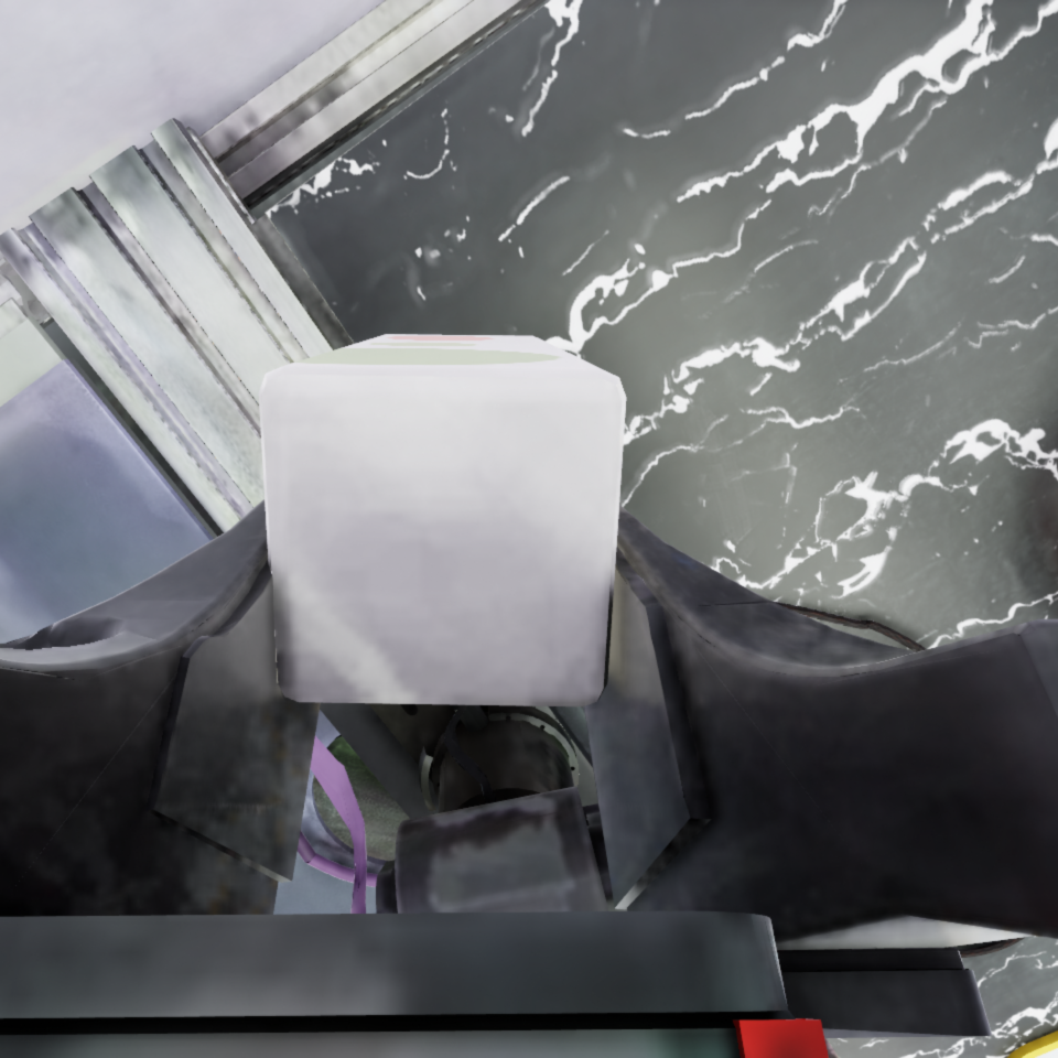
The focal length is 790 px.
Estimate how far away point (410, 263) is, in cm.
31.9
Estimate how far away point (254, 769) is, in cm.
9.6
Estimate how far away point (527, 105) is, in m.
0.302
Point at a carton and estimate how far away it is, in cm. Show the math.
Pixel: (476, 492)
Endpoints: (265, 516), (618, 522)
Size in pixels = sqrt((618 - 265)**2 + (522 - 516)**2) = 353 px
Physical size ~ 4.3 cm
Depth = focal length * physical size / size in pixels = 790 * 4.3 / 353 = 9.6 cm
